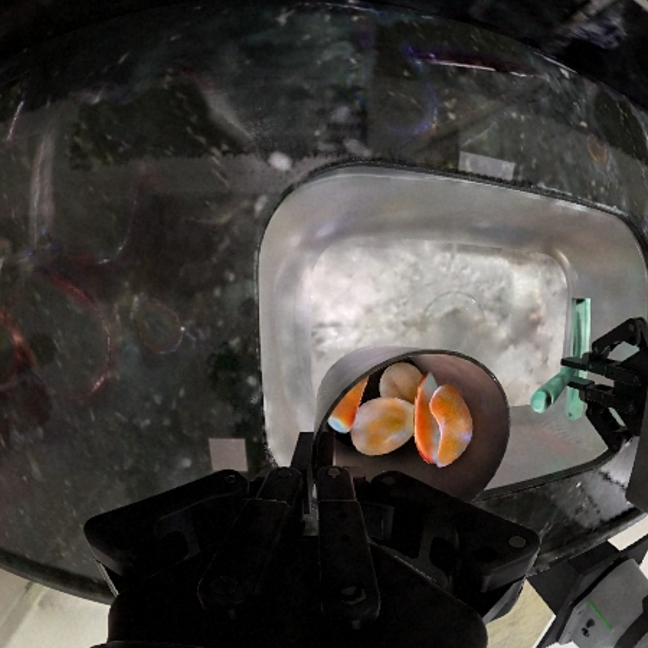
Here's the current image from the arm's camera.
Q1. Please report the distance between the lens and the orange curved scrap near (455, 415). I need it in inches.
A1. ~7.0 inches

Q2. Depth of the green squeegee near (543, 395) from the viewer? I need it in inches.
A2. ~9.0 inches

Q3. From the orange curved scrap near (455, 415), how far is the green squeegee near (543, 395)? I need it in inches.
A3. ~4.4 inches

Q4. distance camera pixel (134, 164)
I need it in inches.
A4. ~8.6 inches

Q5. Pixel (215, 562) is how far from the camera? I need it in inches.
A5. ~2.4 inches

